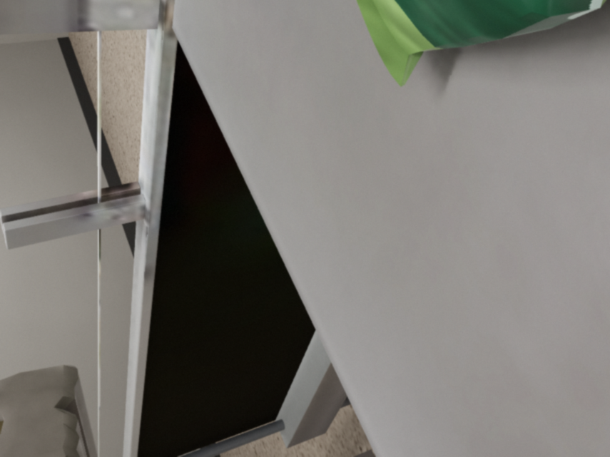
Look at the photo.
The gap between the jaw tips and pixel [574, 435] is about 207 mm.
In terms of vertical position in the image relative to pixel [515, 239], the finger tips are further down.
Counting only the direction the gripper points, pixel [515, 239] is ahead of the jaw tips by 169 mm.
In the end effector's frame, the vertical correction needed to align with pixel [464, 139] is 38 mm down.
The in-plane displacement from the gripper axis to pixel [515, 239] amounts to 68 mm right and 70 mm down.
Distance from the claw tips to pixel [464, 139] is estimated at 216 mm.
